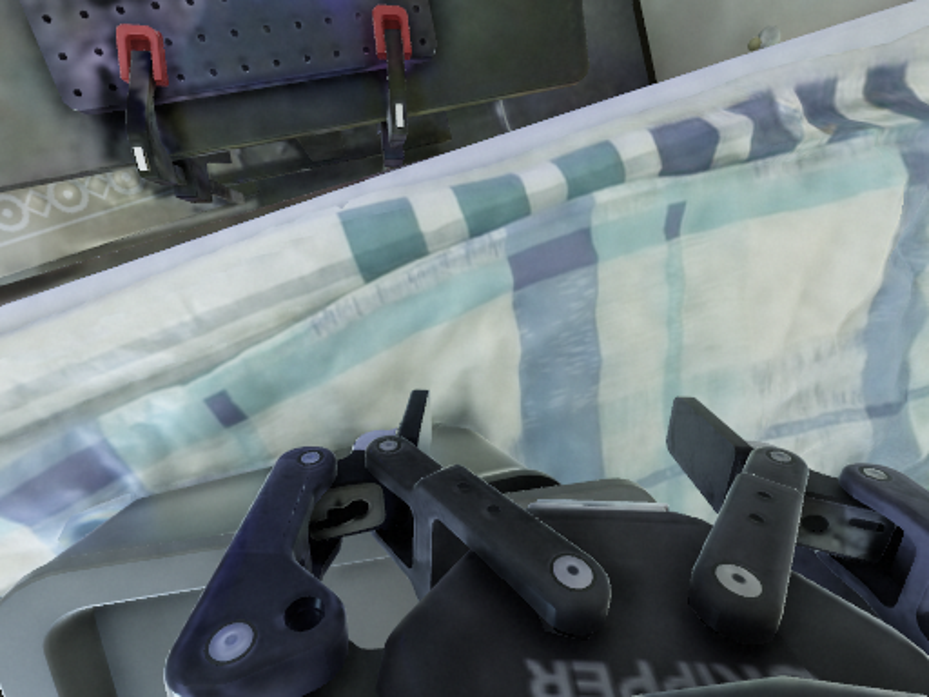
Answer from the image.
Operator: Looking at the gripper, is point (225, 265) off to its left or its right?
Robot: left
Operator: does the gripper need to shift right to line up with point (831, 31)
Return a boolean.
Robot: True
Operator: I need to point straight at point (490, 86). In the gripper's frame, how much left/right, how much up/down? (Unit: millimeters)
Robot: In the gripper's frame, pointing the fingers straight at point (490, 86) calls for a shift of 12 mm to the left and 186 mm up.
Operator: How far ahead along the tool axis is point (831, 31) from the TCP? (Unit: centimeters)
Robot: Point (831, 31): 22.9 cm.
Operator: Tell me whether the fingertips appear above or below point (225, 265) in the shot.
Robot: The fingertips appear below point (225, 265) in the shot.
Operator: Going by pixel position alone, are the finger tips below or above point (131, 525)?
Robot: In the frame, the finger tips are above point (131, 525).
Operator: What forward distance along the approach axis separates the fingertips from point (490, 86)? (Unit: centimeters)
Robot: Approximately 33.6 cm.
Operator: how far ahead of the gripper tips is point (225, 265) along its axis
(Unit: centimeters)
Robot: 6.9 cm.
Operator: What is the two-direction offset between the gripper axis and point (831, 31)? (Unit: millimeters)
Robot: It's 236 mm to the right and 196 mm up in the gripper's frame.
